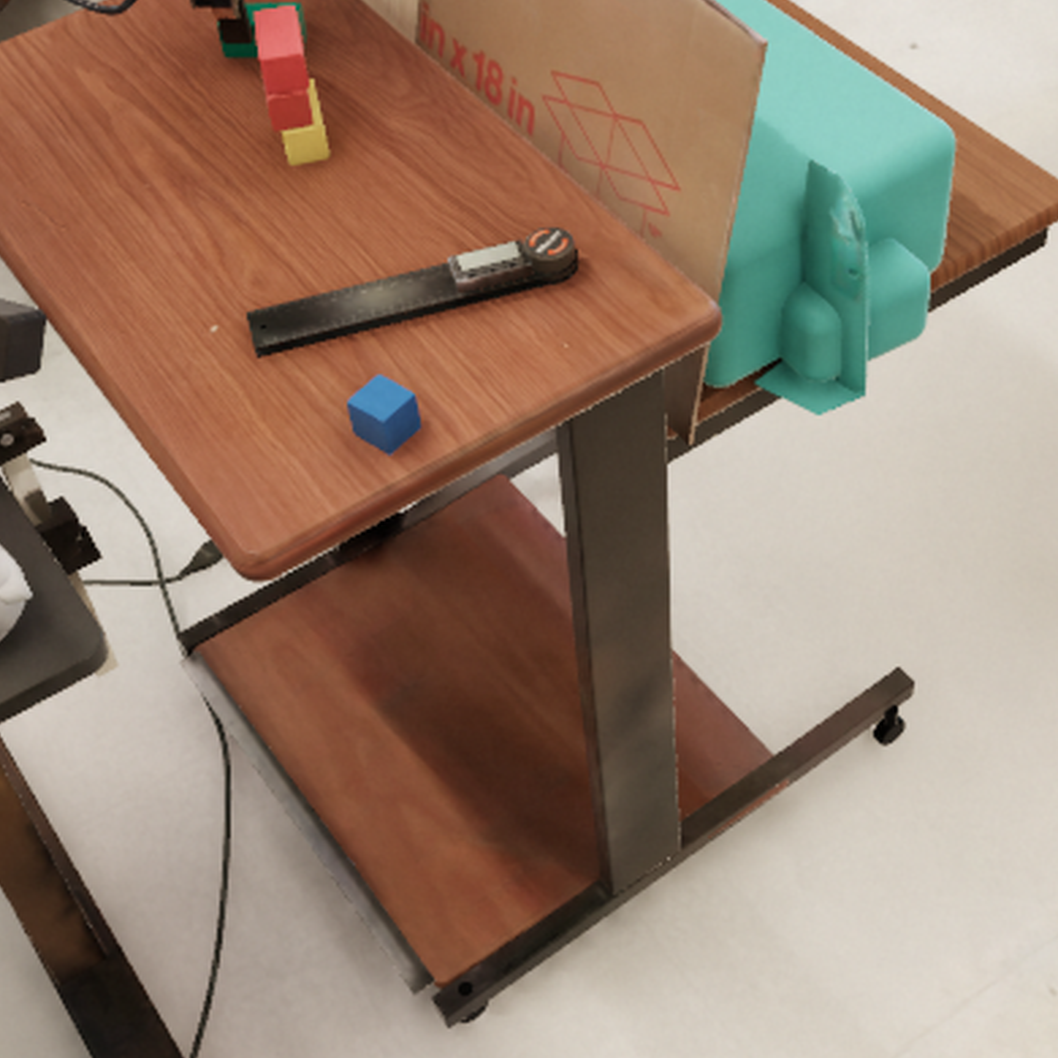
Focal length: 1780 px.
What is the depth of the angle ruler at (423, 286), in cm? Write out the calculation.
Real size ≈ 21.4 cm
Edge pixels: (249, 329), (576, 249)
Size in pixels = √((576 - 249)² + (329 - 249)²) = 337 px
Depth = focal length · real size / size in pixels = 1780 · 21.4 / 337 = 113.0 cm
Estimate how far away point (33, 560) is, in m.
1.051
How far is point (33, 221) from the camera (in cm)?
123.5
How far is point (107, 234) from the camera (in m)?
1.218
